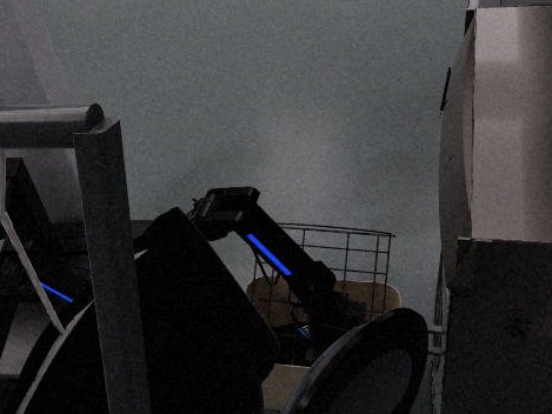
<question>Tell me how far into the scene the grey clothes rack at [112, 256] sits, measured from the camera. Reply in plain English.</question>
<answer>Somewhere near 51.8 cm.</answer>
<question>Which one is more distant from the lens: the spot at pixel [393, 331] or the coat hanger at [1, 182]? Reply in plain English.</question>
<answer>The spot at pixel [393, 331] is further.</answer>
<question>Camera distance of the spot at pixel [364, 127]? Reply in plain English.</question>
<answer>Around 265.9 cm.</answer>
